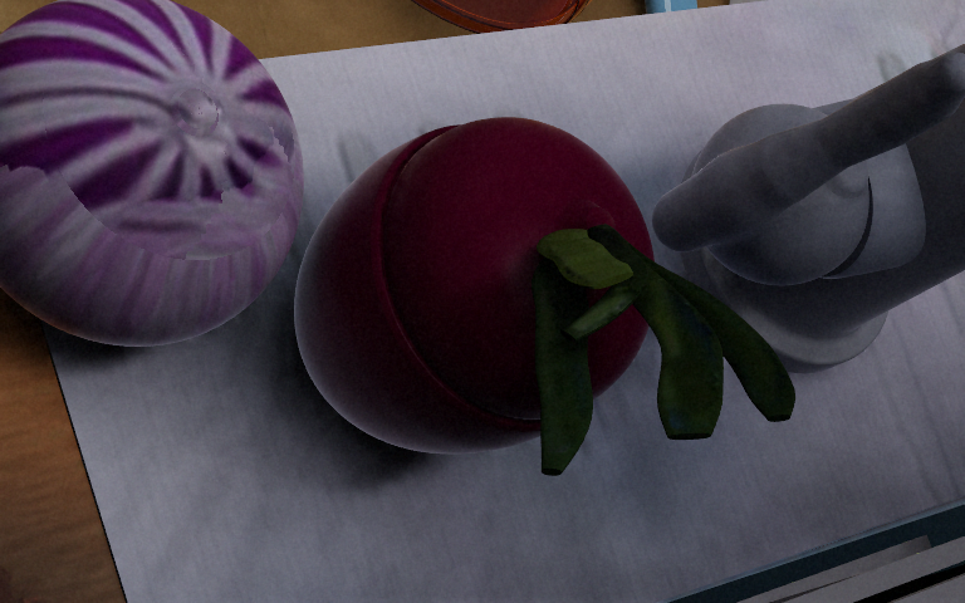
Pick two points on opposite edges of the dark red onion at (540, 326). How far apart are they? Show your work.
Real size ~ 5.4 cm
Edge pixels: (403, 448), (648, 231)
Size in the image = sqrt((648 - 403)**2 + (448 - 231)**2) = 327 px
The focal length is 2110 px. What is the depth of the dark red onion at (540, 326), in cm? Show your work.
Distance = focal length * real size / size in the image = 2110 * 5.4 / 327 = 34.8 cm
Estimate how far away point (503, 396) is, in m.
0.33
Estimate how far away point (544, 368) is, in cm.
29.4
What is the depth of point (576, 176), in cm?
33.5
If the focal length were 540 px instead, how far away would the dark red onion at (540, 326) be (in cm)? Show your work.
Distance = focal length * real size / size in the image = 540 * 5.4 / 327 = 8.9 cm
